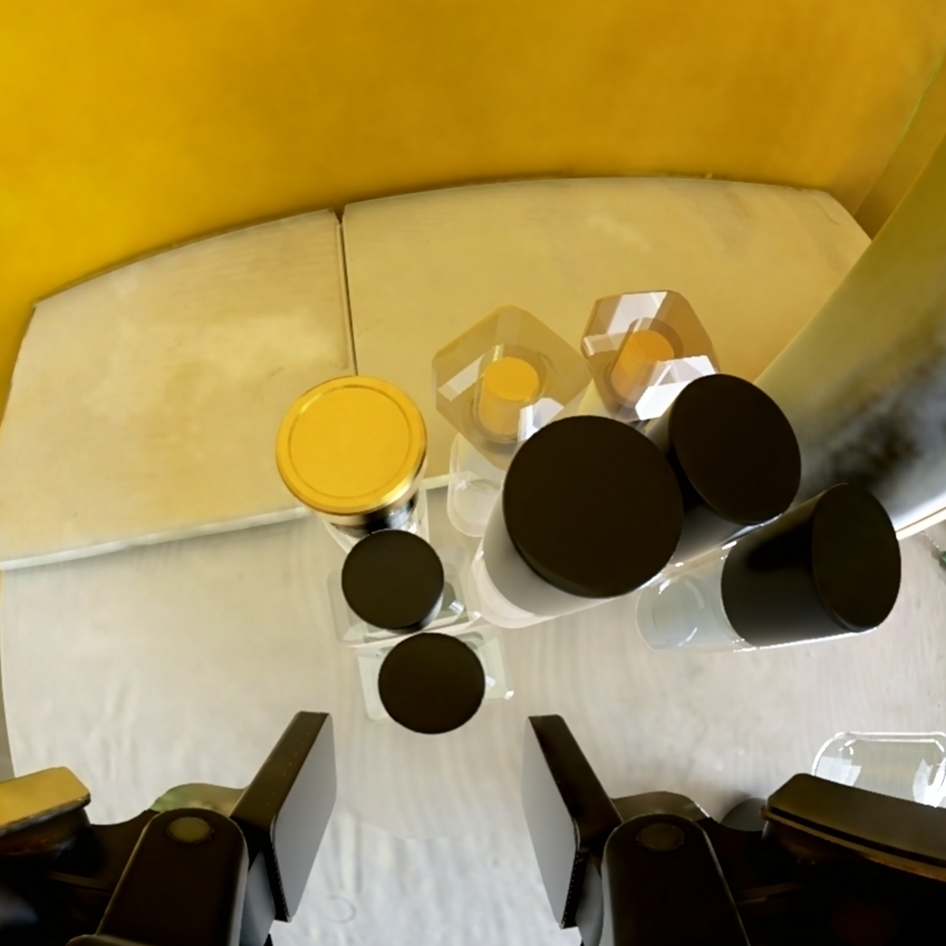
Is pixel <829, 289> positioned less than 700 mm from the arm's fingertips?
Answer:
yes
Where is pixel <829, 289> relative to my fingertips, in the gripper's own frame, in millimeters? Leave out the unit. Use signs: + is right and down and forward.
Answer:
247, -167, 117
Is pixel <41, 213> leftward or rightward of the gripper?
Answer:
left
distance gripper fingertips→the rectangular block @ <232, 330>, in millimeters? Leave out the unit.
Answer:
181
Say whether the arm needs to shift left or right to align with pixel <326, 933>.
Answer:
left
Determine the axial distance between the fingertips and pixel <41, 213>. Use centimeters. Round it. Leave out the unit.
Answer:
7
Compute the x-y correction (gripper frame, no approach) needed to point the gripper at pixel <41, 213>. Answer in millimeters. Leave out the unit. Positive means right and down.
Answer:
-203, -185
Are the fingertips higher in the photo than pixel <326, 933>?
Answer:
yes
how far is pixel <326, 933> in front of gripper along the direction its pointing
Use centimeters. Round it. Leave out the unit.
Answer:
3
